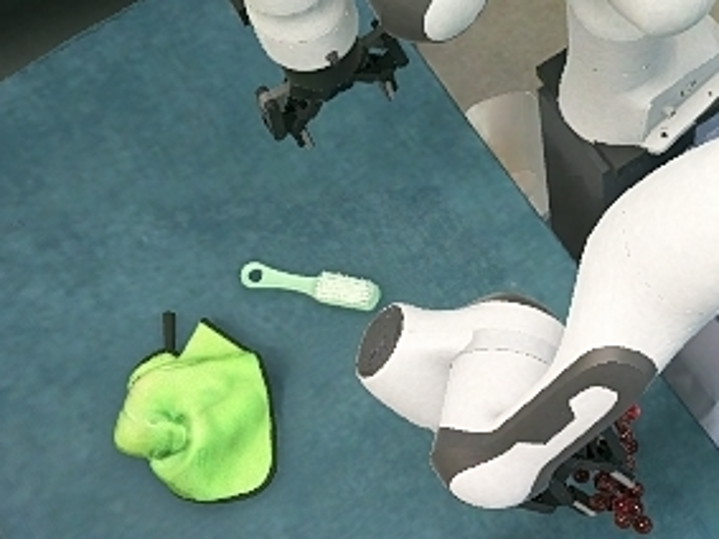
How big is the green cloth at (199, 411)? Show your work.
Actual size ≈ 18.7 cm
Opposite edges: (132, 376), (276, 451)
Size in pixels = sqrt((276 - 132)^2 + (451 - 376)^2) = 162 px
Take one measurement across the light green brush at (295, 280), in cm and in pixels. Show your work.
Actual size ≈ 16.4 cm
Opposite edges: (244, 269), (378, 298)
Size in pixels = sqrt((378 - 244)^2 + (298 - 269)^2) = 137 px
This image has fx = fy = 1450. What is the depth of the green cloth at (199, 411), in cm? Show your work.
Depth = focal length * actual size / size in pixels = 1450 * 18.7 / 162 = 167.4 cm
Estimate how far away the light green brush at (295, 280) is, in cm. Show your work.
Depth = focal length * actual size / size in pixels = 1450 * 16.4 / 137 = 173.6 cm
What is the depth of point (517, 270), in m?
1.688
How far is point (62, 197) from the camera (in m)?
1.740
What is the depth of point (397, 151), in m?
1.747
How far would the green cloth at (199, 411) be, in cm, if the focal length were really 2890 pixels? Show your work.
Depth = focal length * actual size / size in pixels = 2890 * 18.7 / 162 = 333.6 cm
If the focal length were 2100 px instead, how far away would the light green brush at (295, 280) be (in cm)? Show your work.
Depth = focal length * actual size / size in pixels = 2100 * 16.4 / 137 = 251.4 cm
